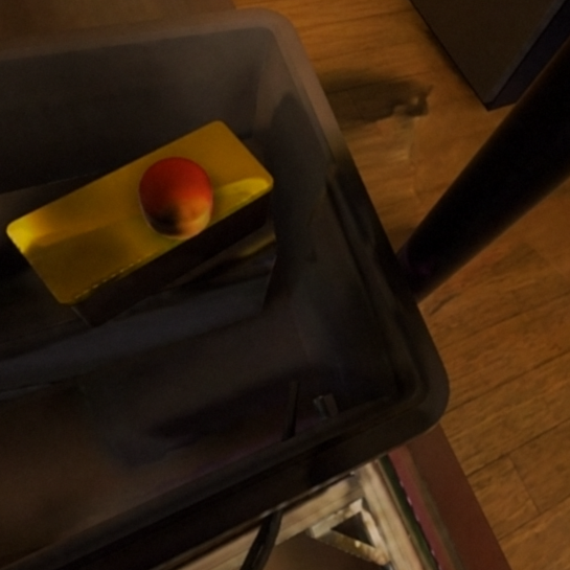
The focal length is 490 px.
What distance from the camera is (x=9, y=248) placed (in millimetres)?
255

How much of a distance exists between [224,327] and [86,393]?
0.099m

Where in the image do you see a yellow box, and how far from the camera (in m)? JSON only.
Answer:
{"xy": [107, 268], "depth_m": 0.210}

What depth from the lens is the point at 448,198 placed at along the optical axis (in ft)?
0.638

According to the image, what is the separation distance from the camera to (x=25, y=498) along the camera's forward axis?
327mm

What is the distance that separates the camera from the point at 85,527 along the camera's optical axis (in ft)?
1.066

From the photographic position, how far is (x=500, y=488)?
1101 mm

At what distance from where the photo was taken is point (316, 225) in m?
0.269

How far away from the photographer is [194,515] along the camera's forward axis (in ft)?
0.606

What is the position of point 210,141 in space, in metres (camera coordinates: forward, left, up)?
(0.233, 0.033, 0.071)

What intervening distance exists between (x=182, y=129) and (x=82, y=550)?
23.4 centimetres

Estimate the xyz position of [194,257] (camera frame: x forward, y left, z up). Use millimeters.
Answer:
(247, 42, 17)

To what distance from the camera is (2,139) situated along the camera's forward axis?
0.279 m
